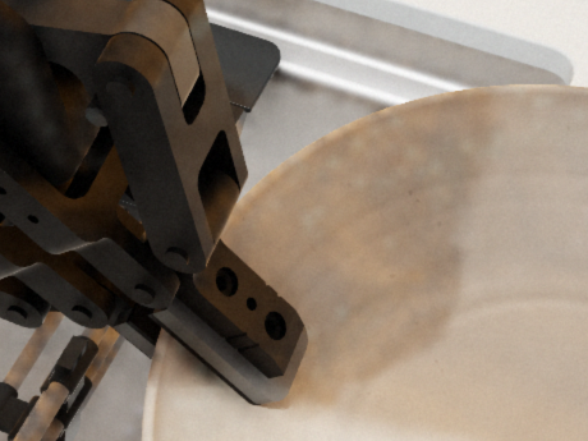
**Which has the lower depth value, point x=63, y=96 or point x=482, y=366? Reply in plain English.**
Comparing how far point x=63, y=96 and point x=482, y=366 are from the camera, the nearer is point x=63, y=96.

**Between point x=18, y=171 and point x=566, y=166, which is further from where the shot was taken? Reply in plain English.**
Ranking point x=566, y=166 and point x=18, y=171 by depth, the farther comes out as point x=566, y=166.

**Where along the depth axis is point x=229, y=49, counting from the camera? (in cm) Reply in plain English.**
The camera's distance to point x=229, y=49 comes out to 62.6 centimeters.

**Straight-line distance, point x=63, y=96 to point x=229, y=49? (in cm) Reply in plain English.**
The direct distance between point x=63, y=96 and point x=229, y=49 works out to 33.3 centimeters.

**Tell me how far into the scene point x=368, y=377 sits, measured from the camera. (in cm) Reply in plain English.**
The estimated depth of point x=368, y=377 from the camera is 36.5 centimeters.

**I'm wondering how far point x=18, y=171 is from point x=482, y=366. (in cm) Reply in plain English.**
A straight line from point x=482, y=366 to point x=18, y=171 would be 13.0 centimeters long.

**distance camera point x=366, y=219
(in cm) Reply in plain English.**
Seen from the camera, point x=366, y=219 lies at a depth of 37.6 centimeters.

